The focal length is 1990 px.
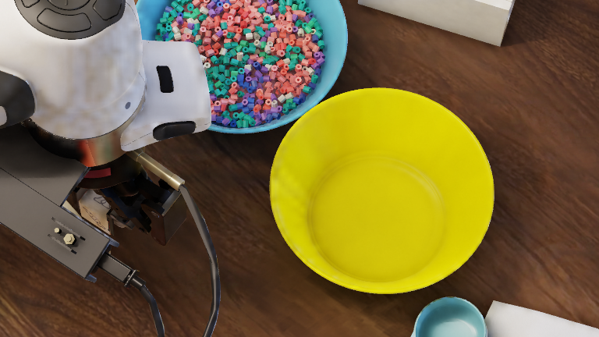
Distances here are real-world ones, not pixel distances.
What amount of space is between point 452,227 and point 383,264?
6.4 cm

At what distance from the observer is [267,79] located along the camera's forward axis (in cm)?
162.5

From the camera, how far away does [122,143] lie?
4.522ft

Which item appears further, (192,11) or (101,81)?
(192,11)

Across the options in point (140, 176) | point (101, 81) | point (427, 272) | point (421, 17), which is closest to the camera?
point (101, 81)

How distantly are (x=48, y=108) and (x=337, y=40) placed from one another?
1.226 feet

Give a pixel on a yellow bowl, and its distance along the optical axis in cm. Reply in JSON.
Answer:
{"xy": [338, 207], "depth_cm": 162.6}

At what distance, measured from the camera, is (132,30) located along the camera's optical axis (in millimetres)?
1280

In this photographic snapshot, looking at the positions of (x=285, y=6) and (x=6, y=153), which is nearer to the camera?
(x=6, y=153)

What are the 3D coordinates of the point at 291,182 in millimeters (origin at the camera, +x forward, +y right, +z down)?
(1594, -7, 12)

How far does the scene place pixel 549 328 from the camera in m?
1.582

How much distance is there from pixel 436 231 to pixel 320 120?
13.1cm

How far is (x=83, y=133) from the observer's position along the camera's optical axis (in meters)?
1.347

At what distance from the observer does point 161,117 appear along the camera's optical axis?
1.377m

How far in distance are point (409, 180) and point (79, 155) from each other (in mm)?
359

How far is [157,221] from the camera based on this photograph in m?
1.475

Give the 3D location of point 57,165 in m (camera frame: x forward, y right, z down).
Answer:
(1.382, -0.168, -0.002)

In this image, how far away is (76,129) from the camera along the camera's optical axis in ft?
4.408
